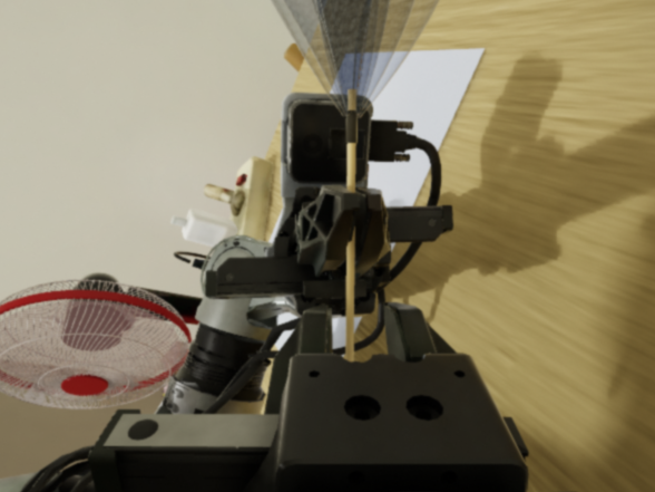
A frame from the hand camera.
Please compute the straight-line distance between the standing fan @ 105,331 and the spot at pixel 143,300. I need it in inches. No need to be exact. Best guess: 5 inches.
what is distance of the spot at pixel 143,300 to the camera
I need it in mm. Estimated at 880 millimeters.
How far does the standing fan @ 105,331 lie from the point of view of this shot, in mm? It's 915 millimeters away.
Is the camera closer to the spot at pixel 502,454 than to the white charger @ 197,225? yes
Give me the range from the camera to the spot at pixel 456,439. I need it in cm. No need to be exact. Maybe 7 centimeters.
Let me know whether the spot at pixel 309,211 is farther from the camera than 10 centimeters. yes
